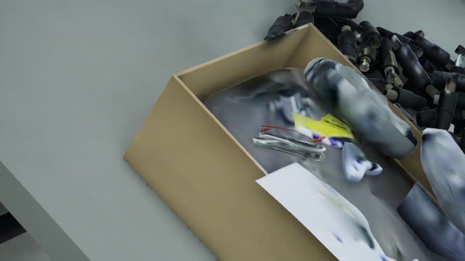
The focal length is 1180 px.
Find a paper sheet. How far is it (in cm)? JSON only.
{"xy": [344, 225], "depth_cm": 84.7}
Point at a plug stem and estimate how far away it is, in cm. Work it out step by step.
Location: (447, 107)
Edges: (438, 102), (455, 105)
Size in pixels = √((455 − 438)² + (105 − 102)²) = 17 px
Actual size ≈ 1.7 cm
Depth = focal length × actual size ÷ size in pixels = 1180 × 1.7 ÷ 17 = 118.0 cm
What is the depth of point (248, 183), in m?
0.852
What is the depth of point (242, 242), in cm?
86.8
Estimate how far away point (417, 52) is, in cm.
114.9
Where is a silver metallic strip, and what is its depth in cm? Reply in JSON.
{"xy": [292, 143], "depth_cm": 88.6}
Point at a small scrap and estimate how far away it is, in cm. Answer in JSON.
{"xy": [354, 170], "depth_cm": 89.6}
